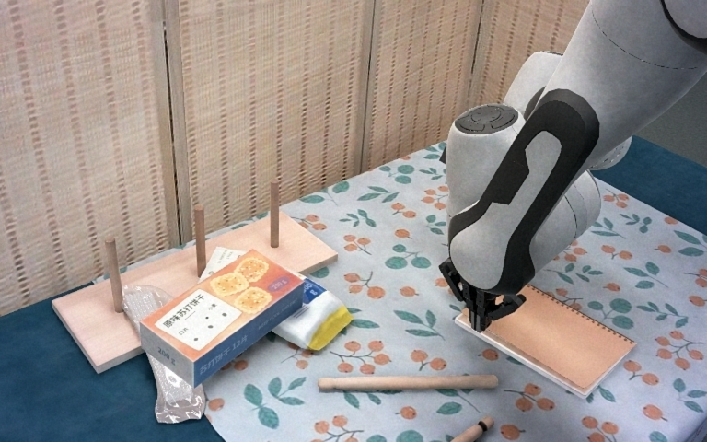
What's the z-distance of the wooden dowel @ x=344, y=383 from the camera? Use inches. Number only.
38.9
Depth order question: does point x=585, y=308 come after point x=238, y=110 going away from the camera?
no
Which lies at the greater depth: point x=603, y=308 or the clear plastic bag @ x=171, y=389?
point x=603, y=308
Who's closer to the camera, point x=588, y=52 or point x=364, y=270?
point x=588, y=52
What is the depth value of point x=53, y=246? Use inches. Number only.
46.4
